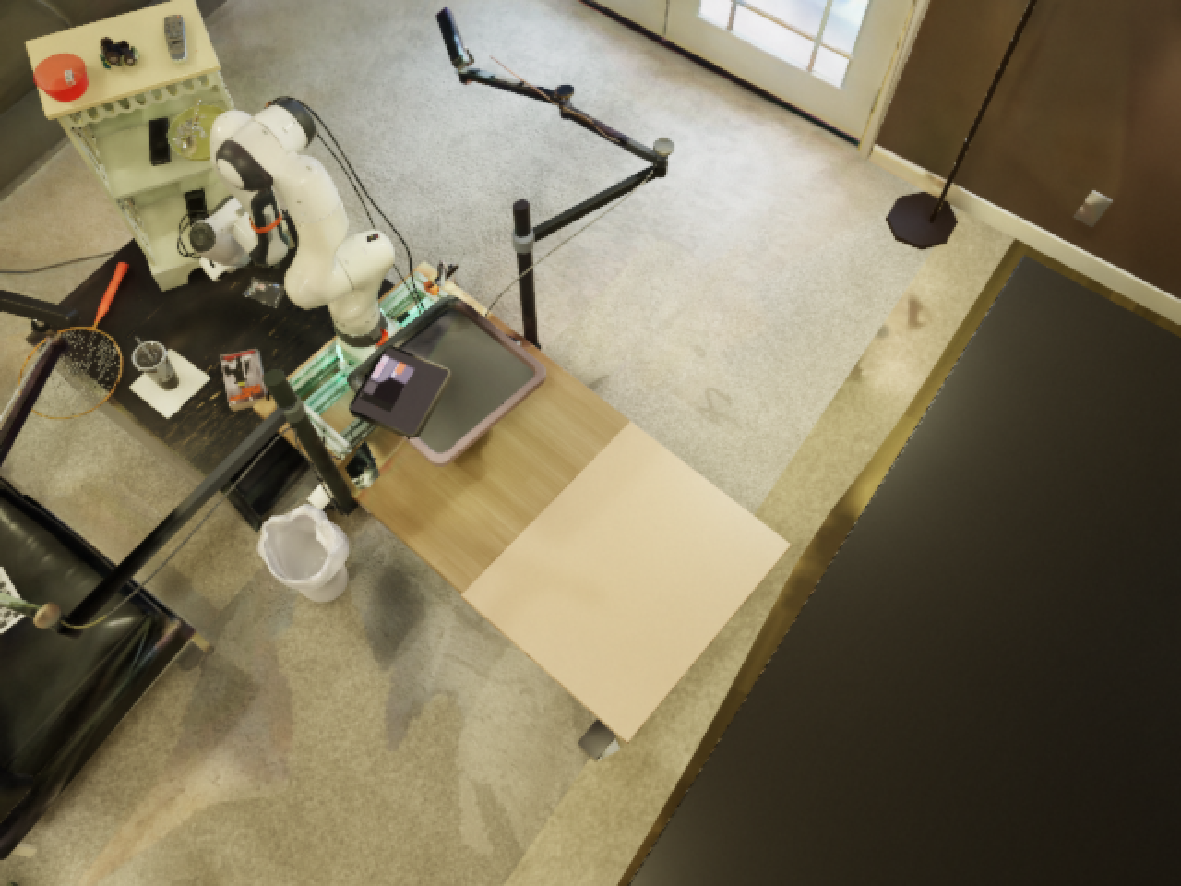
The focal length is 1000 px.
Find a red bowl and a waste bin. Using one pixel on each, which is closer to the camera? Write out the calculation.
Red bowl: pixel (47, 69), depth ~ 240.3 cm
Waste bin: pixel (305, 549), depth ~ 307.3 cm
Compare the depths: 240.3 < 307.3
Closer to the camera: red bowl
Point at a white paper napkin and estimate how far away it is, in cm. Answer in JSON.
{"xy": [159, 401], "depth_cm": 289.6}
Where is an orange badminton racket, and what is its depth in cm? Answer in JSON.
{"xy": [104, 301], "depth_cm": 300.8}
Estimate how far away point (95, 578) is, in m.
2.702
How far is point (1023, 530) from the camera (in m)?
2.237
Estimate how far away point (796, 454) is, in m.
3.298
